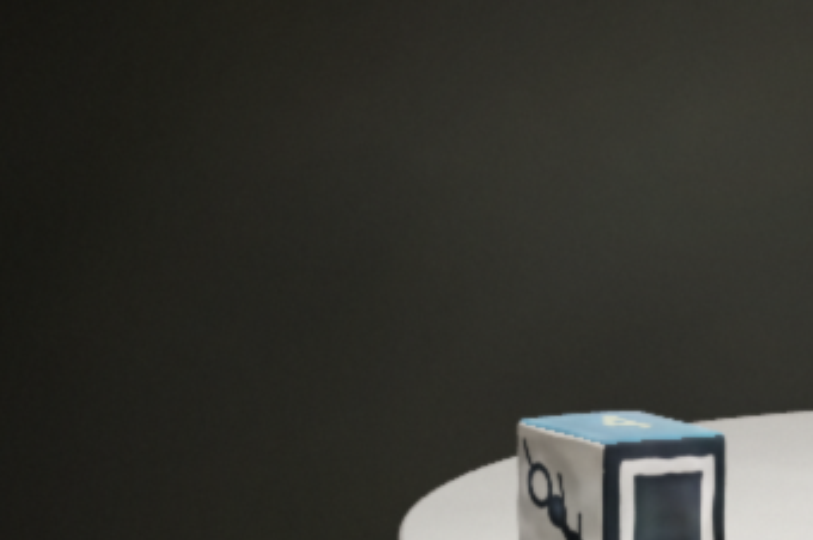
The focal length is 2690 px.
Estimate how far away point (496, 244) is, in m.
2.013
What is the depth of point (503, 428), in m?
2.039
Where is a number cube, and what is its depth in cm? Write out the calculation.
Location: (594, 498)
Edges: (516, 505), (724, 505)
Span in pixels = 724 - 516 = 208 px
True span: about 10.8 cm
Depth = focal length * true span / span in pixels = 2690 * 10.8 / 208 = 139.7 cm
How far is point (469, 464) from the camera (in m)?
2.034
